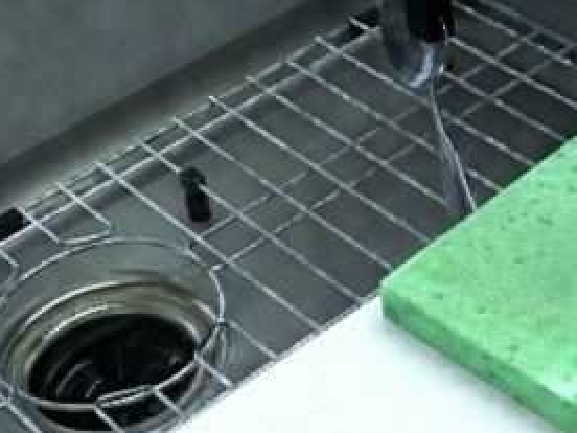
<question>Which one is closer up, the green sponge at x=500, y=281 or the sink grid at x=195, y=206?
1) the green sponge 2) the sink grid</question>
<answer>1</answer>
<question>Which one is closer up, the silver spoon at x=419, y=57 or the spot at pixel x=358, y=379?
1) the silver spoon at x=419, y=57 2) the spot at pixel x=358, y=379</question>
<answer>2</answer>
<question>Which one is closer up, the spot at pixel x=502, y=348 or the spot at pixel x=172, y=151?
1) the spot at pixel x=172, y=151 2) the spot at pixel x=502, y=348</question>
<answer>2</answer>
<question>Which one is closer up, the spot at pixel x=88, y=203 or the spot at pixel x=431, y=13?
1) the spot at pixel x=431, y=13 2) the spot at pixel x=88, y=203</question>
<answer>1</answer>
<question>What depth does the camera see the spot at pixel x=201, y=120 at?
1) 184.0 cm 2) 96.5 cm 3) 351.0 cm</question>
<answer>2</answer>
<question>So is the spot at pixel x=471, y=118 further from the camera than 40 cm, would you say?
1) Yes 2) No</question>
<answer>1</answer>
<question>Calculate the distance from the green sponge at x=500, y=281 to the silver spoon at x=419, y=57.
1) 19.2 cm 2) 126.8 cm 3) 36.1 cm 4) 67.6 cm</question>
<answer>3</answer>
